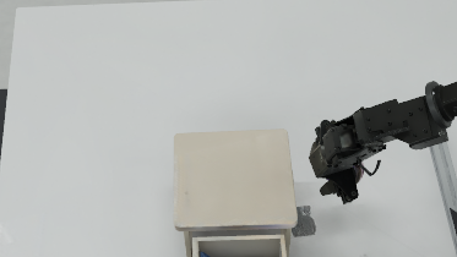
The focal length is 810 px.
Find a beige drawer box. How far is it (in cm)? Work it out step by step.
Position in the image: (230, 176)
Endpoints: (173, 198), (295, 194)
Span in pixels = sqrt((295 - 173)**2 + (198 - 194)**2) = 122 px
Actual span ~ 15.0 cm
Distance = focal length * actual span / span in pixels = 810 * 15.0 / 122 = 99.6 cm
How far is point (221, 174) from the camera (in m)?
1.020
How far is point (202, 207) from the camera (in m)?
0.993
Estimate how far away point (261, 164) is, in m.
1.026
